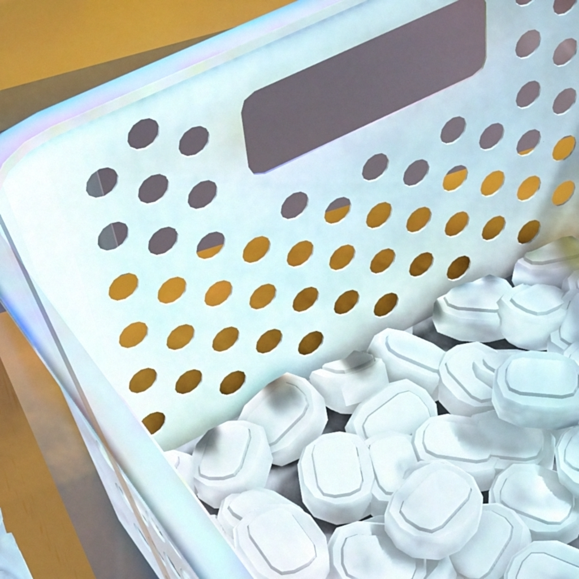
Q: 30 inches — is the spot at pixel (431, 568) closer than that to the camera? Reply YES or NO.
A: YES
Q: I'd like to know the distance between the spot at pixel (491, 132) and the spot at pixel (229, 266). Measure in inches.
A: 33.9 inches
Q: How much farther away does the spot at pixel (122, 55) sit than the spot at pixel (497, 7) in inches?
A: 5.3 inches
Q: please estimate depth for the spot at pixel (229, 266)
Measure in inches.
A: 15.9 inches
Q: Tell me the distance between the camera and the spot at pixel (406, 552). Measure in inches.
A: 15.1 inches
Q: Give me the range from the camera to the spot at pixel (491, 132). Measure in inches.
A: 49.0 inches
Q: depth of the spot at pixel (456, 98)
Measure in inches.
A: 16.3 inches
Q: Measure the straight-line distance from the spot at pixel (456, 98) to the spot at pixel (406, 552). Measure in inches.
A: 4.3 inches
